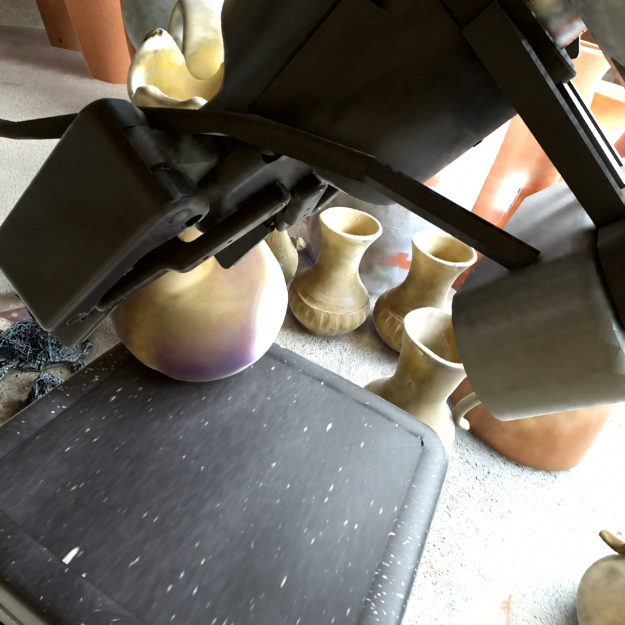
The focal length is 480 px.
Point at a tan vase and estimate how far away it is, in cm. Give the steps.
Pixel: (326, 298)
Endpoints: (323, 335), (343, 207)
Apparent span = √((343 - 323)² + (335 - 207)²) = 130 px
Actual span ≈ 25.0 cm
Distance = focal length × actual span / apparent span = 480 × 25.0 / 130 = 92.3 cm
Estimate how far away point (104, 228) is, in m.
0.104
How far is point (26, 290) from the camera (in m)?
0.121
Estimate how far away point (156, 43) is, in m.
0.346
